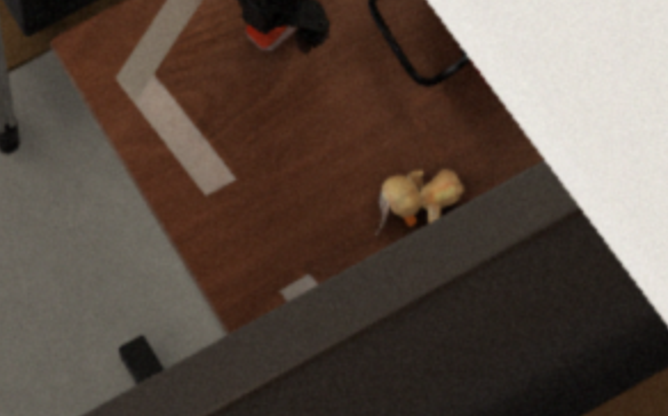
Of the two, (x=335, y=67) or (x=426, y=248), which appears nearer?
(x=426, y=248)

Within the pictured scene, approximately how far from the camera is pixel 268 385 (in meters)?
3.55

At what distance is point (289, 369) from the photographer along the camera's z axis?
3.55m

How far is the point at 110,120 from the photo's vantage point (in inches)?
153.49

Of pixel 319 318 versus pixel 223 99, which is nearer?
pixel 319 318

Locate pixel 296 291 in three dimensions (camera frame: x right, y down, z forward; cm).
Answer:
(-3.2, 7.1, 384.4)

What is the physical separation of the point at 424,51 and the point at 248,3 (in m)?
0.19

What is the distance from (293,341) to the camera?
11.661 ft

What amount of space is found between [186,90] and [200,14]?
72 mm

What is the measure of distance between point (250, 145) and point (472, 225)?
35.9 centimetres

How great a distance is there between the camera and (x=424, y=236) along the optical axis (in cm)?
358.6

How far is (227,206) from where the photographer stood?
387.1cm

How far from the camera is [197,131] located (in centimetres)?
389.5

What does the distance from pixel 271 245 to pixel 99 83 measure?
21.2 centimetres

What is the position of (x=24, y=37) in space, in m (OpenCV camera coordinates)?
(-0.317, -0.174, 4.605)

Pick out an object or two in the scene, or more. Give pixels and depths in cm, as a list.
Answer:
- pale yellow plush toy [435,195]: 385.3 cm

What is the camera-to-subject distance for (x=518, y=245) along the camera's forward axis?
3.59m
